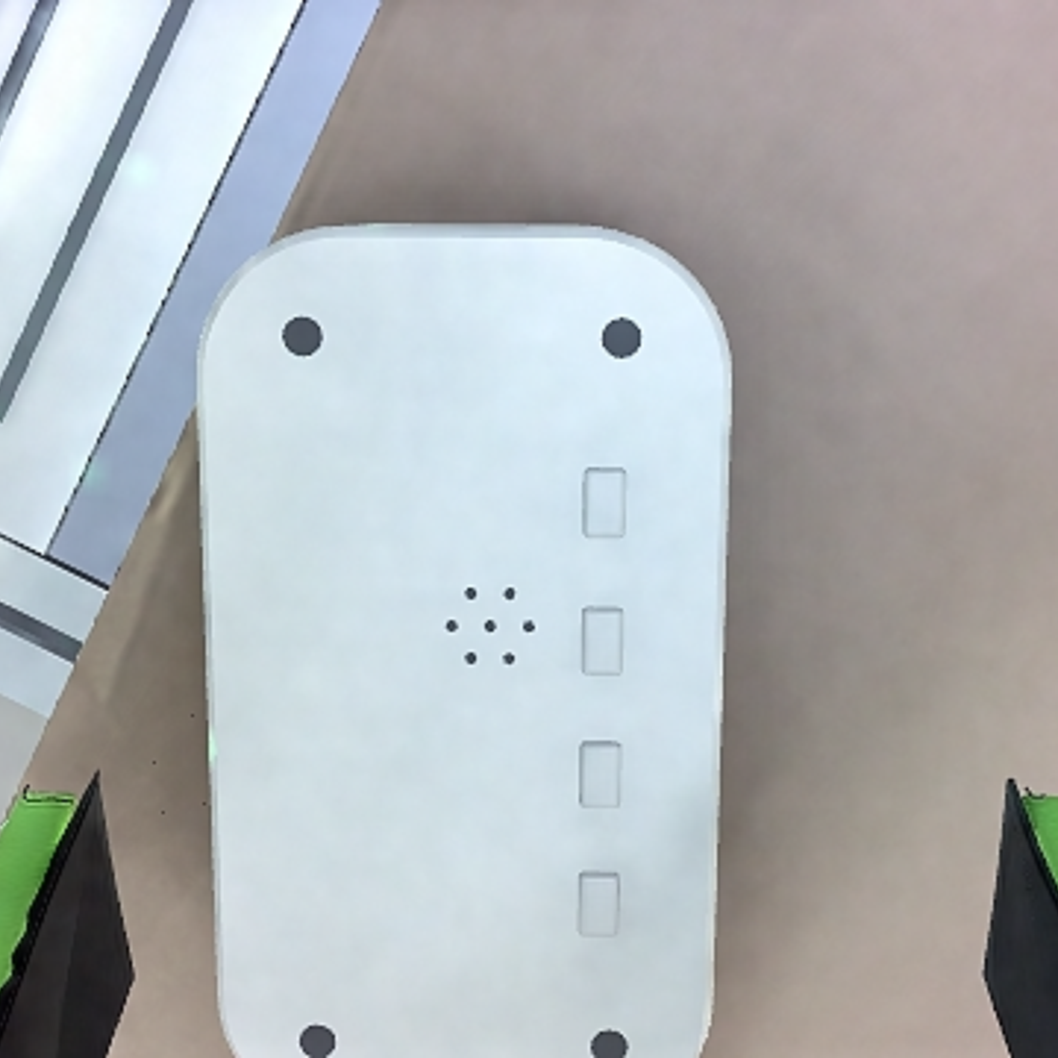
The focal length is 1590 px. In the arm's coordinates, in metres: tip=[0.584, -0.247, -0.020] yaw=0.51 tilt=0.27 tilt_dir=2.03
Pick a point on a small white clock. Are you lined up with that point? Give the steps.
Small white clock: pixel (392, 865)
Where the gripper would land: (552, 639)
Gap right in the image: about -0.024 m
Gap up in the image: about -0.035 m
Image right, in the arm's axes = (cos(yaw), sin(yaw)) = (cos(0.51), sin(0.51)) = (0.873, 0.488)
Image up, in the arm's axes = (-sin(yaw), cos(yaw)) = (-0.488, 0.873)
Move = gap right * image right + gap up * image up = -0.024 * (0.873, 0.488) + (-0.035) * (-0.488, 0.873) = (-0.004, -0.042) m
Target = tip + move = (0.584, -0.247) + (-0.004, -0.042) = (0.580, -0.289) m
Distance to move = sqrt((-0.004)^2 + (-0.042)^2) = 0.042 m
Lined up (within 0.02 m)? 0.042 >= 0.02, so no
